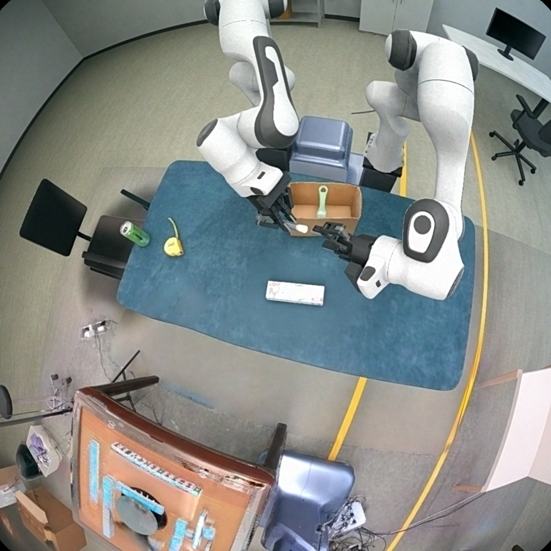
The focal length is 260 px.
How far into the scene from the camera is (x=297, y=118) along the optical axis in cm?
46.4

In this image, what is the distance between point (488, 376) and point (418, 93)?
75.82 inches

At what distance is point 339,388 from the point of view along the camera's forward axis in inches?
58.77

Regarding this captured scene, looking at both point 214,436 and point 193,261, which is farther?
point 214,436

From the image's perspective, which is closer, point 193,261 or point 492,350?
point 193,261

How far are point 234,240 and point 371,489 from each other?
179.2 cm

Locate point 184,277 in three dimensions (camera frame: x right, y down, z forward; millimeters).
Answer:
(-352, 7, 977)

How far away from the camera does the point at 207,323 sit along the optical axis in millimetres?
923

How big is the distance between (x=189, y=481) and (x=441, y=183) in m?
1.257

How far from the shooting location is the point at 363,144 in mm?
1886

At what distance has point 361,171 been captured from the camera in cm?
148.3

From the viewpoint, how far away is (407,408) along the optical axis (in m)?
1.398

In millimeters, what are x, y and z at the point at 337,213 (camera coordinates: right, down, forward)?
(232, -234, 957)

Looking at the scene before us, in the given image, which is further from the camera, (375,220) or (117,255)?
(117,255)

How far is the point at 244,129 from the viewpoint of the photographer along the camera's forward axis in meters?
0.487

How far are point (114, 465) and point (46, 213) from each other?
1.359m

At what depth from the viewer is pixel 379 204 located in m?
0.953
